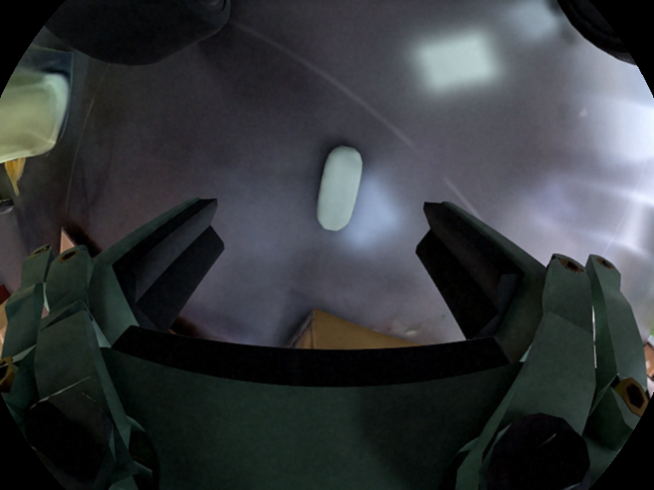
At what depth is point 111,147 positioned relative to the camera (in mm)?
144

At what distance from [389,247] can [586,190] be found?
0.257m

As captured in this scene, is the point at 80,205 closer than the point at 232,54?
No

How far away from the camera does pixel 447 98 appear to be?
14.1 cm

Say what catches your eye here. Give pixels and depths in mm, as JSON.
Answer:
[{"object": "pale green rounded capsule", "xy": [341, 196], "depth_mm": 158}]

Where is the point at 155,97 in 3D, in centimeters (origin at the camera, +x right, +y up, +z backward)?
(-13.1, 11.3, -13.2)

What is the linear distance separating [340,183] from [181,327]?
21.5cm

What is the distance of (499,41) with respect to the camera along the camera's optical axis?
0.116 m

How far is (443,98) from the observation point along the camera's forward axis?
141 millimetres

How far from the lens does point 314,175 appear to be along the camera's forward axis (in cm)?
16.4

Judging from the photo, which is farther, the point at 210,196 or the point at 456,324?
the point at 456,324

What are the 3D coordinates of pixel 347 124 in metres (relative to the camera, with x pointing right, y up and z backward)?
(0.014, 0.080, -0.150)

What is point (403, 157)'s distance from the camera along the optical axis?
0.159m

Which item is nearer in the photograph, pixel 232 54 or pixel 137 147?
pixel 232 54

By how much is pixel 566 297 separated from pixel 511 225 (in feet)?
0.665

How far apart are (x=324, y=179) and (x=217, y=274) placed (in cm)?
11.9

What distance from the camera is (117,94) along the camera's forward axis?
12.5cm

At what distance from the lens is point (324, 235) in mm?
182
